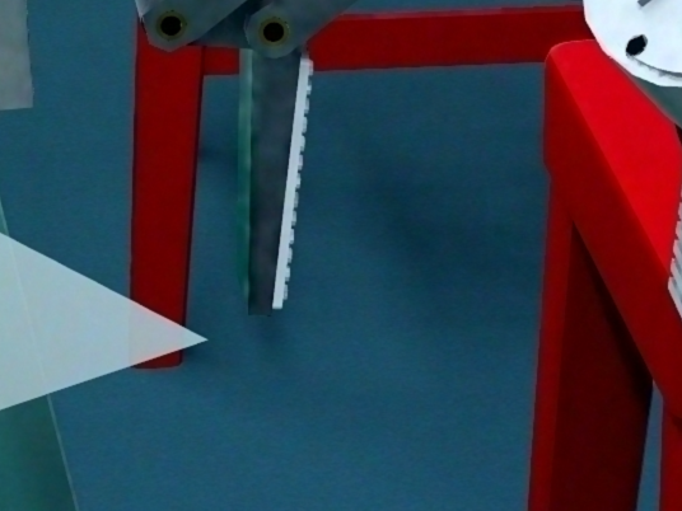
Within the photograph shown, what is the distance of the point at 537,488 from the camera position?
7.726ft

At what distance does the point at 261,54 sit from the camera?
1064 millimetres

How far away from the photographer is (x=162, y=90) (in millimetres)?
3104

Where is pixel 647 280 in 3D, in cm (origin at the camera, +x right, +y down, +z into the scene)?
(11.7, 1.0, 209.1)

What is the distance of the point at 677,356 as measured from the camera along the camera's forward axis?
204.9cm

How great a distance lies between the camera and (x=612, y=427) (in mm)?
2325

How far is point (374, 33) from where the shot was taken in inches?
122.20

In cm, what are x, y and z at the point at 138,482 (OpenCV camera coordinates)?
(-11.2, 12.5, 301.4)

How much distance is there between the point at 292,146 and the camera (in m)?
1.078

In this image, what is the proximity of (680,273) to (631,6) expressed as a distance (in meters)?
0.291

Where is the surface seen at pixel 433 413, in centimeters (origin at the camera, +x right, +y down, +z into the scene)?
(5.2, 9.0, 308.1)

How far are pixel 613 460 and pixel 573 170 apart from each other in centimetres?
16.0

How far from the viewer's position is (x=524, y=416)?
307.2 centimetres

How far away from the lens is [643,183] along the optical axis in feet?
7.024
